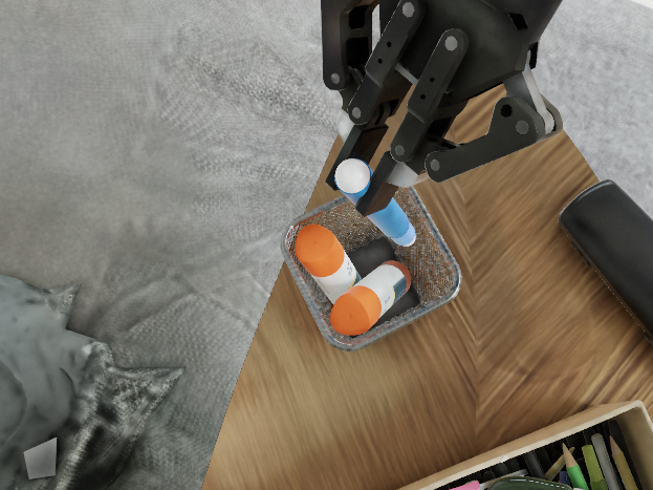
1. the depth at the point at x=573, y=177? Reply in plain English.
It's about 64.4 cm away.
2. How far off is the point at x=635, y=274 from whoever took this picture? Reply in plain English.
It's 58.8 cm away.
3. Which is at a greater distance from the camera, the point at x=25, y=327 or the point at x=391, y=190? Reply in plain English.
The point at x=25, y=327 is further away.
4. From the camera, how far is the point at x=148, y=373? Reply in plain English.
Its depth is about 105.0 cm.
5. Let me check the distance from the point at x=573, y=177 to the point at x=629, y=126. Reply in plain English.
Best guess: 55.9 cm.
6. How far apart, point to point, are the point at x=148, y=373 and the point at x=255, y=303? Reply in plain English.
It comes to 16.3 cm.
